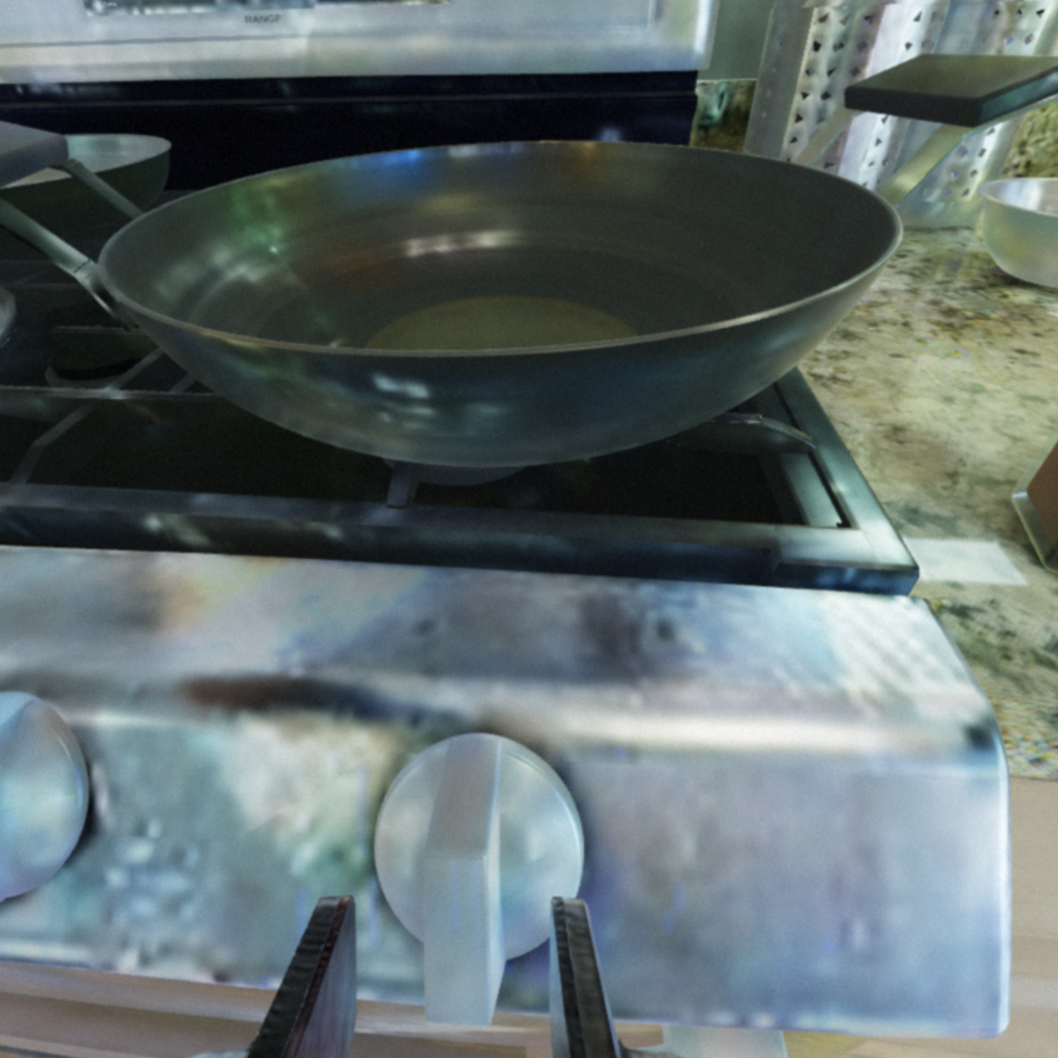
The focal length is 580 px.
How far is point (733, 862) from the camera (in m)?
0.135
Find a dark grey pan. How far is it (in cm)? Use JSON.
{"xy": [280, 292], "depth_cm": 27.2}
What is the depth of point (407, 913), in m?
0.136
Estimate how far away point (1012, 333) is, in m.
0.347
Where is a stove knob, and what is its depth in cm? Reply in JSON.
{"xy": [510, 818], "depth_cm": 13.2}
